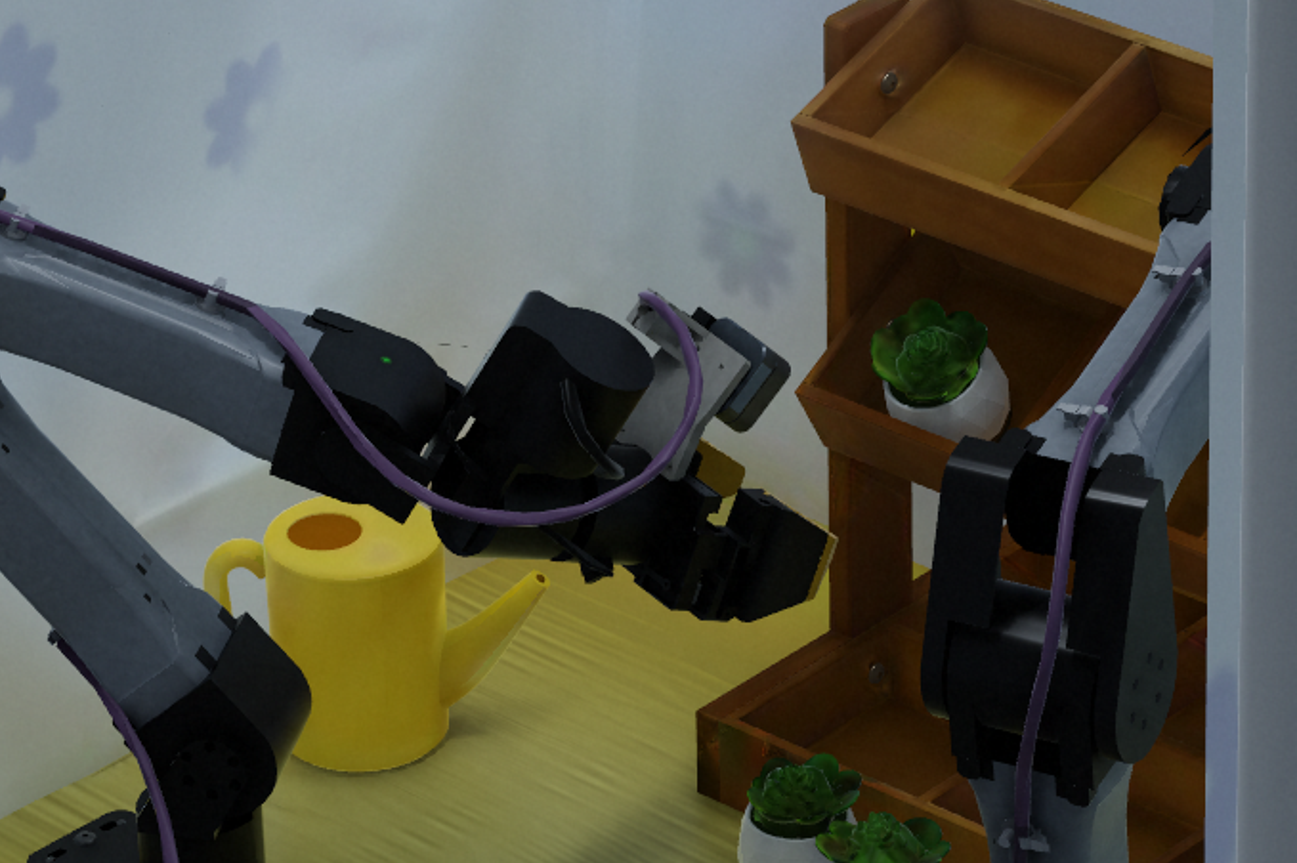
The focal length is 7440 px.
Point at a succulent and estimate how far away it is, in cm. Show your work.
Position in the image: (940, 392)
Endpoints: (886, 401), (994, 355)
Span in pixels = √((994 - 886)² + (401 - 355)²) = 117 px
Physical span ≈ 5.8 cm
Depth = focal length × physical span / span in pixels = 7440 × 5.8 / 117 = 368.8 cm
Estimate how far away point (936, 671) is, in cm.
312.5
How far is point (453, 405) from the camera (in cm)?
353.7
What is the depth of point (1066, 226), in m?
3.554
